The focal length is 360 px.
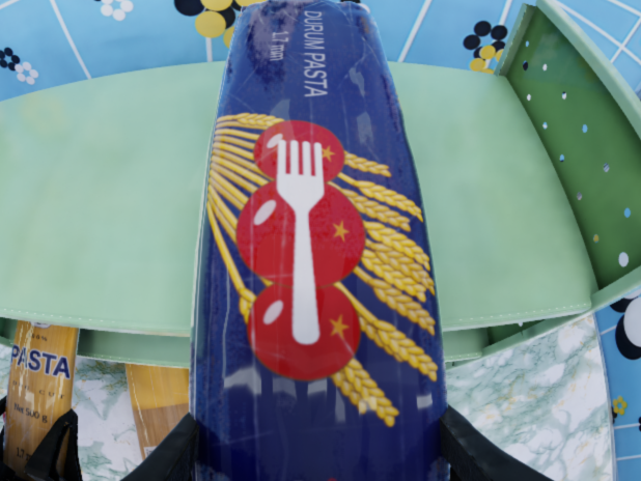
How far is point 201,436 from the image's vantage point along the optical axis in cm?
7.7

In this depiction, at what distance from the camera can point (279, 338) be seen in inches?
3.16

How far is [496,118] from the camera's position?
0.217 meters

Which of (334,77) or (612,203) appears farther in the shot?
(612,203)

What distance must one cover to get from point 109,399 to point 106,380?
2.5 cm

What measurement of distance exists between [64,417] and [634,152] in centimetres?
41.5

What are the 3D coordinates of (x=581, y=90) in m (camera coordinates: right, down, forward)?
(0.161, -0.091, 0.163)

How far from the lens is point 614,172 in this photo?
147 mm

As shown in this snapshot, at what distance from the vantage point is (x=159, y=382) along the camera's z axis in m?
0.348

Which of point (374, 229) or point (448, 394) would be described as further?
point (448, 394)

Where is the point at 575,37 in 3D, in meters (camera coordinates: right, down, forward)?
(0.148, -0.116, 0.145)

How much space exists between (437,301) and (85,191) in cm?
19.4

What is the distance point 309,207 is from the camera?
9.6 cm

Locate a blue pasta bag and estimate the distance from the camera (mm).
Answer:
(299,265), 89 mm

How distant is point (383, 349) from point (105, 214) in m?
0.163

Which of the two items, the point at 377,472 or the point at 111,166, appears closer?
the point at 377,472

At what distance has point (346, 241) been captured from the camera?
0.312ft

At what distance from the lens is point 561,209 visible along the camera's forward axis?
0.606 ft
